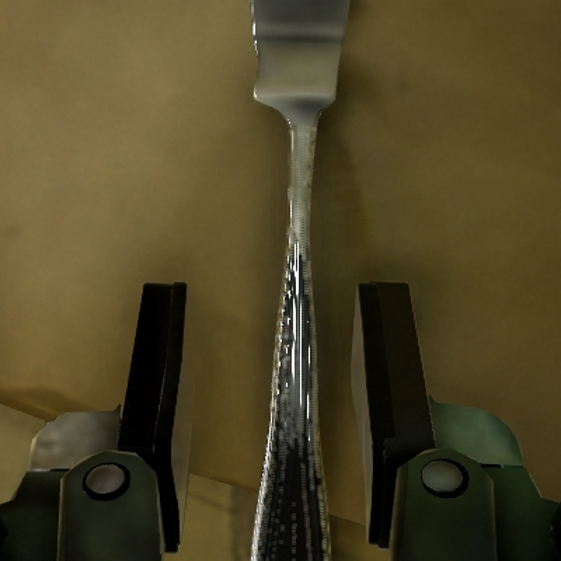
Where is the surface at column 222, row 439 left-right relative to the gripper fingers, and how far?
1.1 cm left
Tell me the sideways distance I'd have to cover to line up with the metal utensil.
0.1 cm right
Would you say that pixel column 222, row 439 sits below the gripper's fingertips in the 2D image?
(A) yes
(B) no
A
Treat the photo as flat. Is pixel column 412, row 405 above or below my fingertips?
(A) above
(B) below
B
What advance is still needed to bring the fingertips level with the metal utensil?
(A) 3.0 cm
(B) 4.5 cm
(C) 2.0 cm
B
